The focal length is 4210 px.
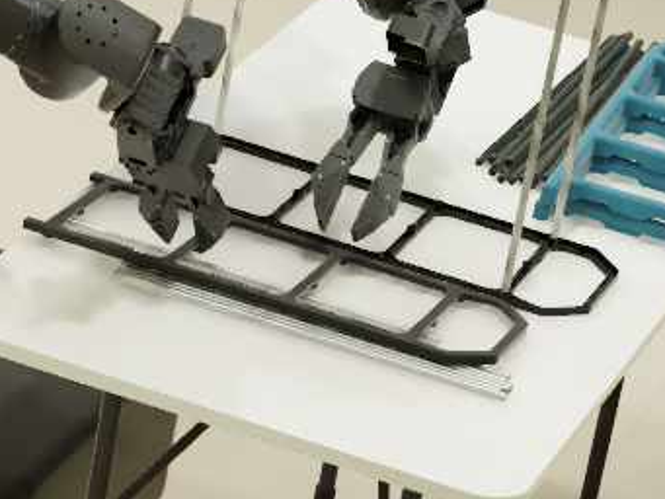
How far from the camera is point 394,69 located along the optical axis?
436.0 cm

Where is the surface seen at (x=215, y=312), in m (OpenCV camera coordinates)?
(-0.116, 0.063, 4.191)

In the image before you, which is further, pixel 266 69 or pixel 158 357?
pixel 266 69

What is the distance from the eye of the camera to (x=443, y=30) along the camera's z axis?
436.6 cm

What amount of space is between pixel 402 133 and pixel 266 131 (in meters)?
0.319

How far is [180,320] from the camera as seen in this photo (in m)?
4.160

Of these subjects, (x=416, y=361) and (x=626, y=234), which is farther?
(x=626, y=234)

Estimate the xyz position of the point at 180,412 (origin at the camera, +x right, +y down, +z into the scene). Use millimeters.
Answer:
(-145, 155, 4008)

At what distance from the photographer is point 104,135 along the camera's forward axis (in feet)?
20.149

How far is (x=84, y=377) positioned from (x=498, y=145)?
821mm

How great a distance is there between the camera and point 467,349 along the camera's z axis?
165.90 inches

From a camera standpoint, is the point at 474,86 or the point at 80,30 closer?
the point at 80,30

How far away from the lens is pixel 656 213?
4.527 meters

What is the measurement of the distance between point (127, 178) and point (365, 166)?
0.951 feet

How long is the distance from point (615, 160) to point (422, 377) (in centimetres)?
63.0

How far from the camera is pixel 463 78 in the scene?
488.5 cm

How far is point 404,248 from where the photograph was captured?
4414 mm
